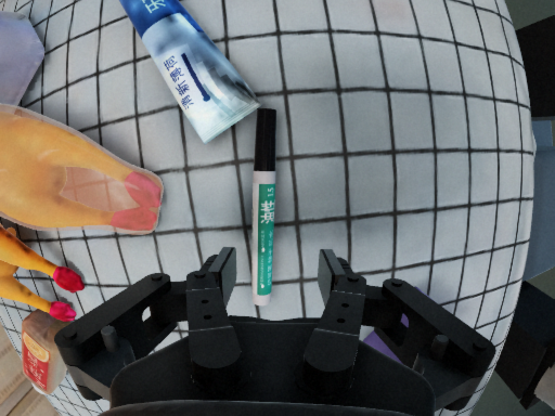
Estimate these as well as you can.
[request] How far to go forward till I'm level with the pen at (263,296) in metres? A rough figure will do. Leave out the unit.
[reply] 0.03
[request] So if I just push forward from here, do I pass within 0.02 m of the pen at (263,296)? Write 1 for yes and 0 for no.
[reply] 0
[request] To line the hand up with the point at (493,194), how far left or right, and how far up or down in metres? A rough figure will do. Leave out the unit. Count right and up as positive.
[reply] (0.19, 0.04)
[request] if the hand moves 0.08 m straight ahead, does it still fall short of the point at (493,194)
Write 1 for yes and 0 for no.
[reply] 0
